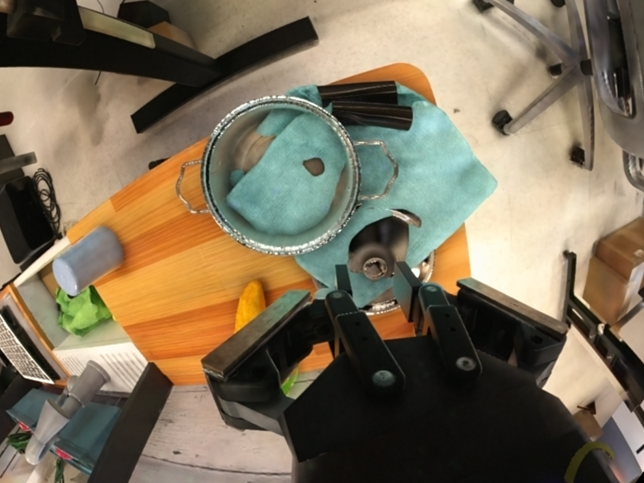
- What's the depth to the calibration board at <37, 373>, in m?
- 0.337 metres
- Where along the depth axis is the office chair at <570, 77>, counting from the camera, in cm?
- 44.4 centimetres
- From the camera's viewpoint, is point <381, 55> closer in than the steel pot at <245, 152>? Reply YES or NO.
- NO
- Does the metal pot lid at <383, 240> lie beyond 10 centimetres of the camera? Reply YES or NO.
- YES
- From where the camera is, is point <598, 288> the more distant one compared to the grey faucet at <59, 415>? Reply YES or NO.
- YES
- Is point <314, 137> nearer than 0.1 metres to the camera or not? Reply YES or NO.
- NO
